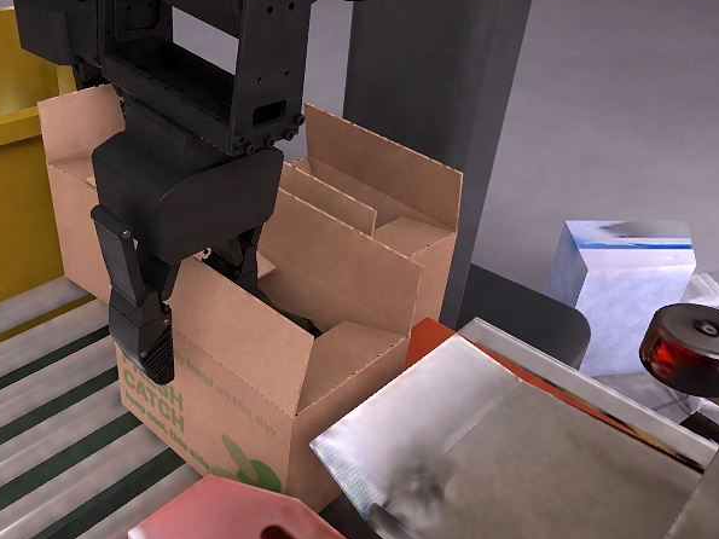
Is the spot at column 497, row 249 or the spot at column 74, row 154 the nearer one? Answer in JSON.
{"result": "spot at column 74, row 154"}
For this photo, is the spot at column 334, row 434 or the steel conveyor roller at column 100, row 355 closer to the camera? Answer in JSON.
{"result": "spot at column 334, row 434"}
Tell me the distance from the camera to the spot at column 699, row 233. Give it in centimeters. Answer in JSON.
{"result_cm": 208.6}
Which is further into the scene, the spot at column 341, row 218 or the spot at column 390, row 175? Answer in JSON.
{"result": "spot at column 390, row 175"}
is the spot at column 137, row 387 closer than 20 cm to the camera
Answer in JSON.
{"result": false}
